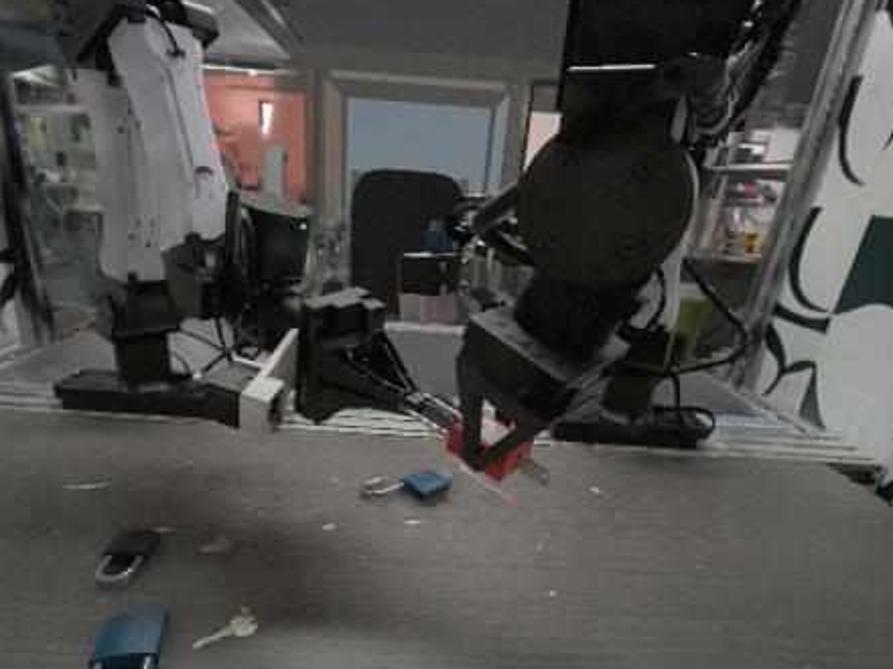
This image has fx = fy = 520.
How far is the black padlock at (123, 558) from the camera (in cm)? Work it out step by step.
Actual size ≈ 5.2 cm
Edge pixels: (105, 581), (147, 529)
Size in the image = √((147 - 105)² + (581 - 529)²) = 67 px
Distance from the camera = focal length × actual size / size in the image = 520 × 5.2 / 67 = 40.4 cm
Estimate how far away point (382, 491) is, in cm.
49.8
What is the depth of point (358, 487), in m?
0.519
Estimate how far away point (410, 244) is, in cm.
211.3
